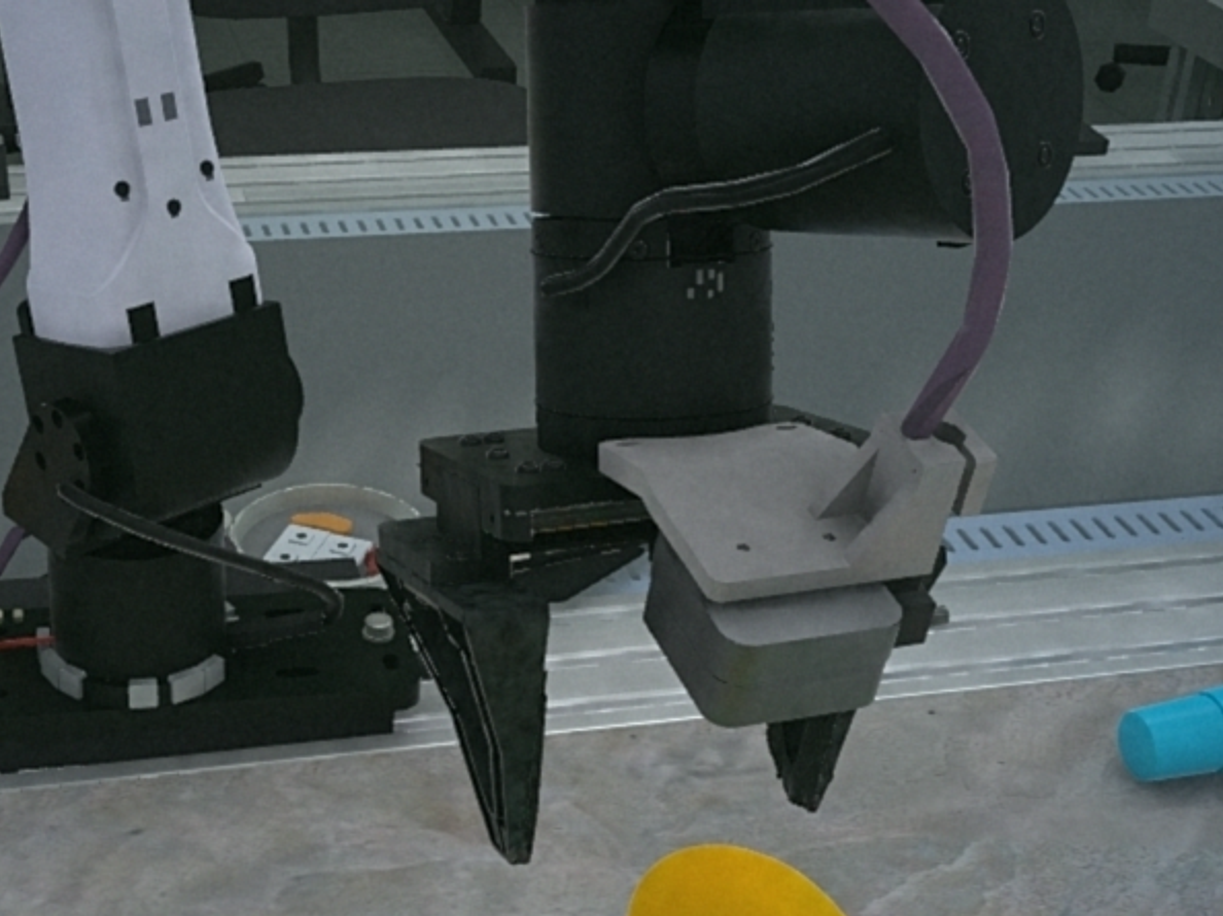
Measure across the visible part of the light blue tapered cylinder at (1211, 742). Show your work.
Real span ≈ 3.0 cm
Endpoints: (1200, 691), (1218, 773)
Span in the image = sqrt((1218 - 1200)^2 + (773 - 691)^2) = 84 px
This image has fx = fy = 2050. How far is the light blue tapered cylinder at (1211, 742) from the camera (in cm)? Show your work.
Distance = focal length * real span / span in the image = 2050 * 3.0 / 84 = 73.2 cm
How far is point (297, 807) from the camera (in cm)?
70.7
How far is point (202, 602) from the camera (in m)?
0.720
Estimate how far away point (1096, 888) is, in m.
0.691
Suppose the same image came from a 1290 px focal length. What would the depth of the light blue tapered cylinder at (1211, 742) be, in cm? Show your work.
Distance = focal length * real span / span in the image = 1290 * 3.0 / 84 = 46.1 cm
